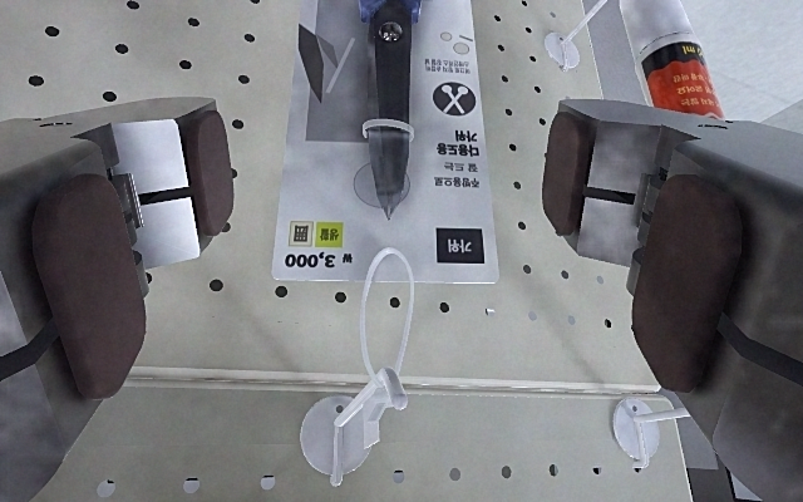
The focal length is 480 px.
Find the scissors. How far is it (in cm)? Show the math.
Location: (378, 193)
Edge pixels: (278, 211), (493, 211)
Span in pixels = 493 - 278 = 215 px
Actual span ≈ 7.5 cm
Depth = focal length * actual span / span in pixels = 480 * 7.5 / 215 = 16.7 cm
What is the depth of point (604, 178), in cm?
11.0
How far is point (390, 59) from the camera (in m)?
0.182
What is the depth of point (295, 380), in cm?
21.8
